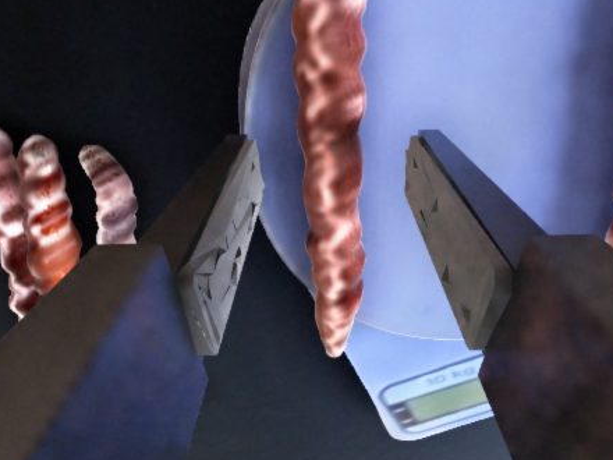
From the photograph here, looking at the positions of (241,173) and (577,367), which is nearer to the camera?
(577,367)

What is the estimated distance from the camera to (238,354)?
184 millimetres

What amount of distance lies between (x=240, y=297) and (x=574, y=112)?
0.150 meters

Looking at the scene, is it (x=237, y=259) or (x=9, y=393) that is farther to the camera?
(x=237, y=259)

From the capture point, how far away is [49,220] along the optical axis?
5.41 inches

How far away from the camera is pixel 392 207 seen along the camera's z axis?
96 mm

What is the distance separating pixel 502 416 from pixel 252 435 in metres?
0.197

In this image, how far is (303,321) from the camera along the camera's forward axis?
0.563ft

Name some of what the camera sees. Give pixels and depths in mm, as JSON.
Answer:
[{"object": "pale copper twist", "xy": [102, 163], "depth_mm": 129}]

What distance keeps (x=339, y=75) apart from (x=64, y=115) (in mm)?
125

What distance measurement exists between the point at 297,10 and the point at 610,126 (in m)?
0.091

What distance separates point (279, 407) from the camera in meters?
0.200

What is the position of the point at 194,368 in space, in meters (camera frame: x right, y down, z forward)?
(-0.014, 0.016, 0.046)

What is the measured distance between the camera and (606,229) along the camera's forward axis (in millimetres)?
95

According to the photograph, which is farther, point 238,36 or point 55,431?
point 238,36

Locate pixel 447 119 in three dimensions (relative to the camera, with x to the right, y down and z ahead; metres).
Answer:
(0.040, -0.032, 0.082)

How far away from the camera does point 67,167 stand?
0.140 metres

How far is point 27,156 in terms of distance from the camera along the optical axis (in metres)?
0.124
